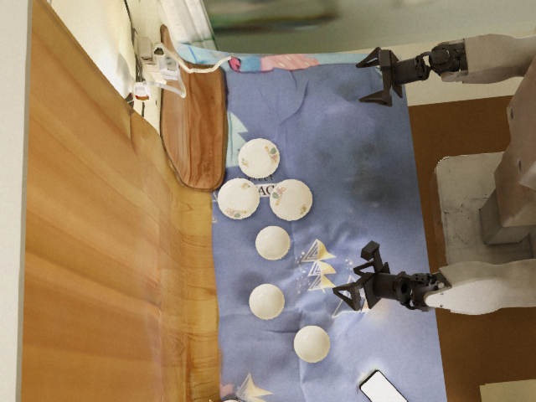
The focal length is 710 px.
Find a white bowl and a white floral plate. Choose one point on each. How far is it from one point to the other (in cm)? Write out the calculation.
White bowl: at (315, 337), depth ~ 180.4 cm
White floral plate: at (263, 157), depth ~ 195.0 cm
Offset across the image ~ 48.0 cm
Depth offset = 195.0 - 180.4 = 14.6 cm
Distance = sqrt(offset across the image**2 + depth offset**2) = sqrt(48.0**2 + 14.6**2) = 50.2 cm
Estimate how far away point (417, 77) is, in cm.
171.1
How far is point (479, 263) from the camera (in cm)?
157.4
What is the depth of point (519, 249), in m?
2.31
